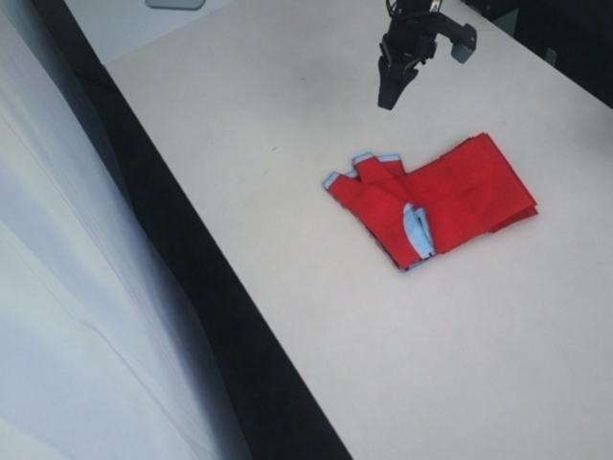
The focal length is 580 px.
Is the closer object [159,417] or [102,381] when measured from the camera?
[102,381]

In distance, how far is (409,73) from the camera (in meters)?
0.79

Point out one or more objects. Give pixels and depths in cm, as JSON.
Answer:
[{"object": "folded shirt", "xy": [412, 236], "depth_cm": 90.7}]

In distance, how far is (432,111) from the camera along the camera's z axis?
3.509ft

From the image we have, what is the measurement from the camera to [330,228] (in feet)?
3.15

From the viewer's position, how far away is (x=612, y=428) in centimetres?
73.8

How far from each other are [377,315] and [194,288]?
1044 millimetres

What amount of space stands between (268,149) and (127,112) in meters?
1.40

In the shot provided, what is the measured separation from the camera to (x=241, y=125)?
111.6 centimetres

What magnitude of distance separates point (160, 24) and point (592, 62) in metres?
0.97

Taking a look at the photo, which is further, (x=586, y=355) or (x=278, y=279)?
(x=278, y=279)

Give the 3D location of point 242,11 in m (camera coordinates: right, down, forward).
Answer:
(-0.143, -0.488, 1.307)

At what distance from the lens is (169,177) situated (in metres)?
2.07

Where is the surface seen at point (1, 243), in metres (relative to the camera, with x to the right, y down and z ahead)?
(-0.142, 0.006, 0.271)

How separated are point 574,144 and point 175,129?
72.3 cm

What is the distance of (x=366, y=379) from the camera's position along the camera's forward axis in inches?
32.10

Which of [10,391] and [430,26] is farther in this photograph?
[430,26]

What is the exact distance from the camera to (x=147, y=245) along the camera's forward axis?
1.26 m
